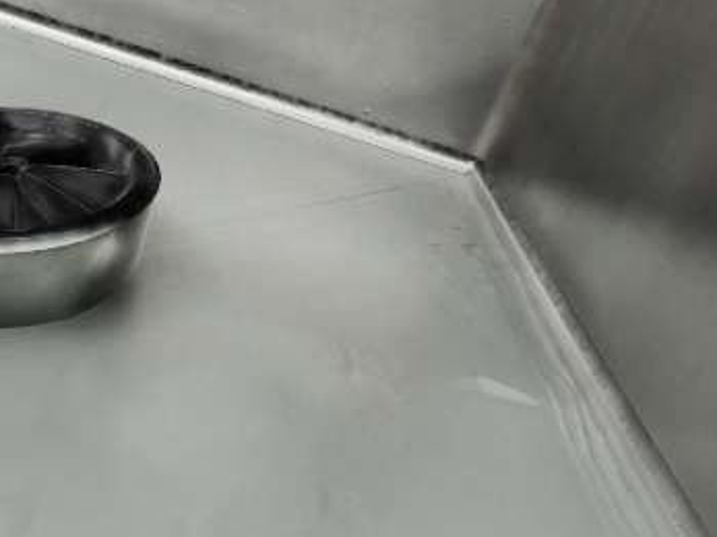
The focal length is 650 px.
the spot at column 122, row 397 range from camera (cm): 15.8
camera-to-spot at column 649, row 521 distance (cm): 18.4
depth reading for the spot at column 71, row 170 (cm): 18.6
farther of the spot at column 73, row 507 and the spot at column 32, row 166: spot at column 32, row 166
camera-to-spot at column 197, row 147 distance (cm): 29.3
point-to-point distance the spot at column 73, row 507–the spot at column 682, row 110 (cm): 21.8
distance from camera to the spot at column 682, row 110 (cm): 22.7
